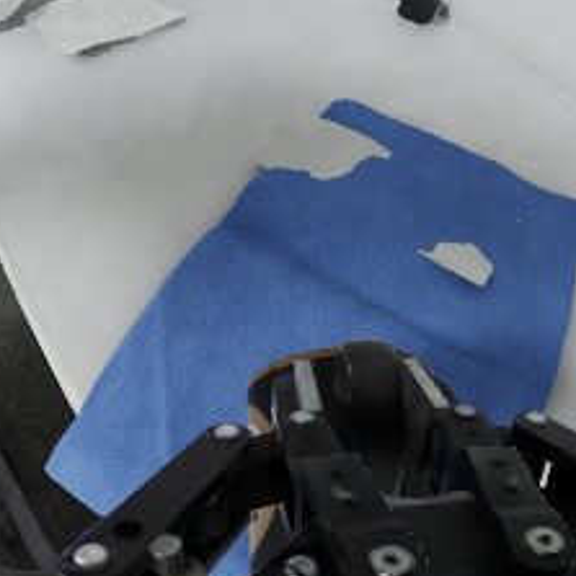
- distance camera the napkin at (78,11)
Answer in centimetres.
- 54.5cm
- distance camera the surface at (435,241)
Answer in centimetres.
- 35.3cm
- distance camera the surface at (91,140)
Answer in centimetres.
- 41.0cm
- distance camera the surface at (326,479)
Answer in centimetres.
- 9.0cm
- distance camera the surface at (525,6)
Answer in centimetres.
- 48.0cm
